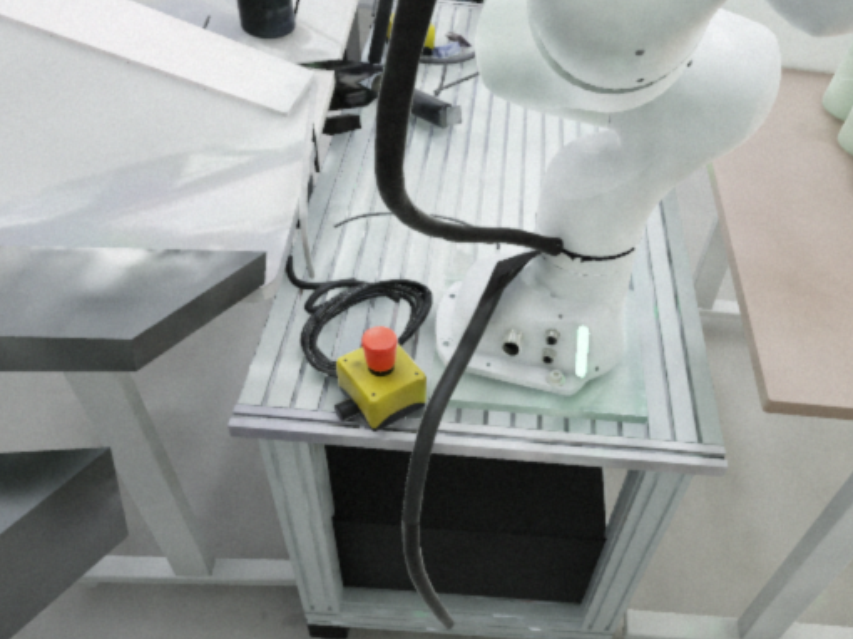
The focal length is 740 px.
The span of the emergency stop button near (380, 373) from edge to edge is 95 millimetres.
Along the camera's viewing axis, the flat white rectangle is 1066 millimetres out.
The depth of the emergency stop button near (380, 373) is 766 millimetres.
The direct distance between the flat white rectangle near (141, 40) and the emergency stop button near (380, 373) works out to 692 millimetres.
